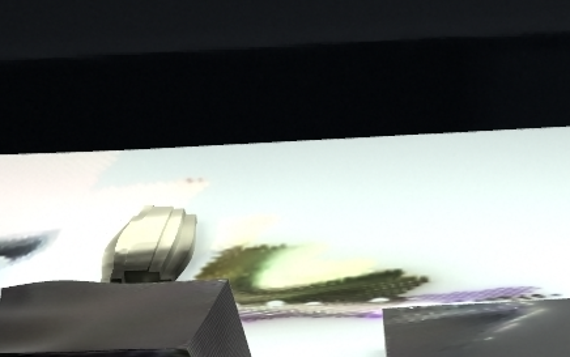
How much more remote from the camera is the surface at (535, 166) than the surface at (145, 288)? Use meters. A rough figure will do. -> 0.7 m
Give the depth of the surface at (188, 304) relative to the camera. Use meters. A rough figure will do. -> 3.5 m
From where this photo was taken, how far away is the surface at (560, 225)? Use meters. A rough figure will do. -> 4.0 m
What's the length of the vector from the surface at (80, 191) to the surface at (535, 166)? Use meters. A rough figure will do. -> 0.5 m
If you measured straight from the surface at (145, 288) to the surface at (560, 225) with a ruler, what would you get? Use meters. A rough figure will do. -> 0.6 m
